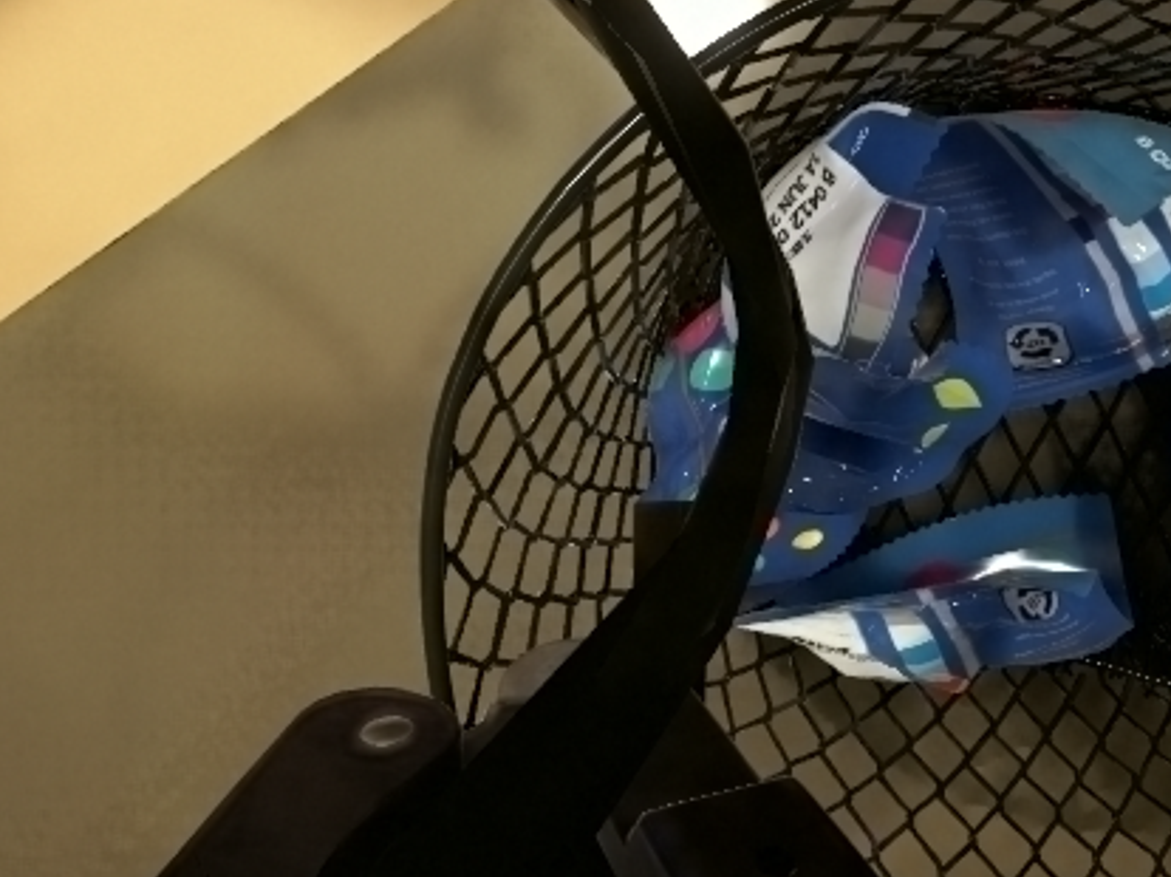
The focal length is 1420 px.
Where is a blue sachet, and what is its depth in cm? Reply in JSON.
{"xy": [1030, 606], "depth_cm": 24.6}
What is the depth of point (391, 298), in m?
0.305
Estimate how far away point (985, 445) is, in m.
0.282
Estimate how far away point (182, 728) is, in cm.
34.1
